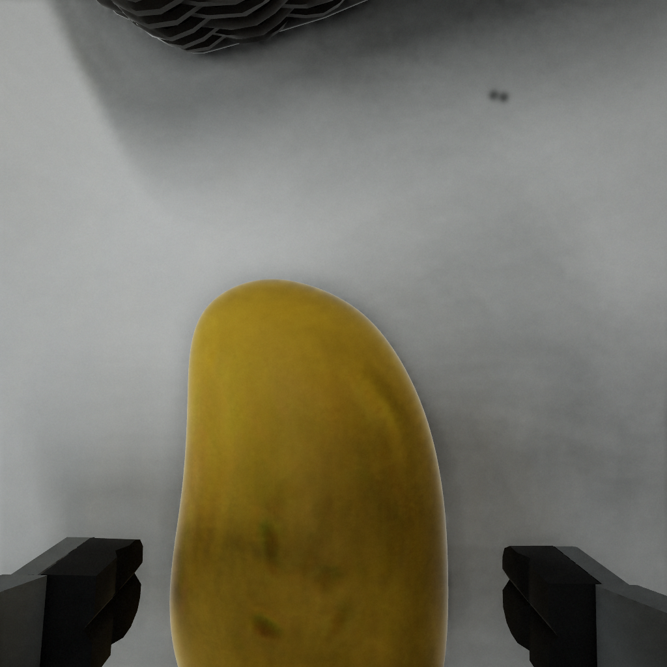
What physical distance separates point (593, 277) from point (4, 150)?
0.180 metres

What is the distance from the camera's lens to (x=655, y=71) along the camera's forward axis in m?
0.116

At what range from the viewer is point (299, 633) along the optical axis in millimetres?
67

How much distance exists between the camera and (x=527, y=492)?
0.120 meters

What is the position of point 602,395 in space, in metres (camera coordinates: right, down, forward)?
(0.084, 0.019, 0.120)

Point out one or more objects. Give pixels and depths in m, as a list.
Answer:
- orange-yellow mango (320, 477): 0.069 m

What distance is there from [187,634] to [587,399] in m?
0.123

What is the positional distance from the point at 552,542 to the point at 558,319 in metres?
0.071

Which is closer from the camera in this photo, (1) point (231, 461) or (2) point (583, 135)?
(1) point (231, 461)

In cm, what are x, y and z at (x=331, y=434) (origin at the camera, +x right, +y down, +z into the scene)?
(0.0, 1.9, 7.1)

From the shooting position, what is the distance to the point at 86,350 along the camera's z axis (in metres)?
0.115

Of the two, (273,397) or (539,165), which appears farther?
(539,165)

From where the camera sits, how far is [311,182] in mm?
115

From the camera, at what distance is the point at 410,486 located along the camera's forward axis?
0.242ft

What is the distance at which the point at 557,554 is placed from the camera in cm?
7.8

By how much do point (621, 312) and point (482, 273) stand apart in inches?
1.77

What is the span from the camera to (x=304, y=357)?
7.4 centimetres
